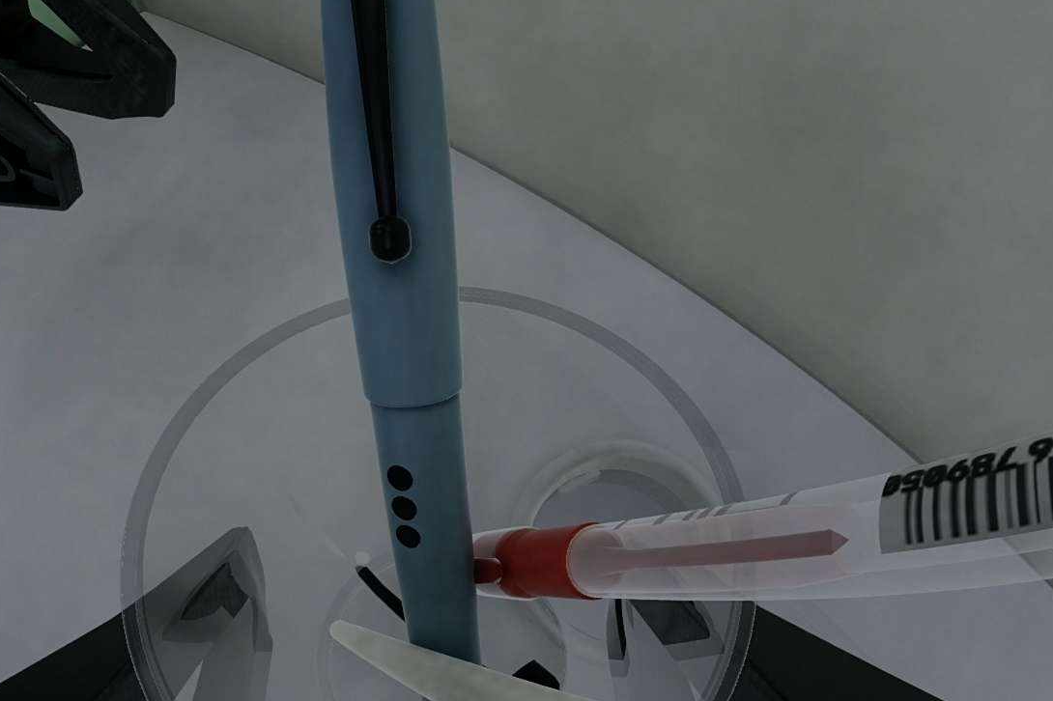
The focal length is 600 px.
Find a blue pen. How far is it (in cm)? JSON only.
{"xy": [441, 593], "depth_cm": 8.4}
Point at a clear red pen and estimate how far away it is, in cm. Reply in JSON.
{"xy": [954, 538], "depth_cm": 2.8}
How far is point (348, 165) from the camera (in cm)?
6.4
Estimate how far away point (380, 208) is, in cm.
6.2
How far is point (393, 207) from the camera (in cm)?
6.2
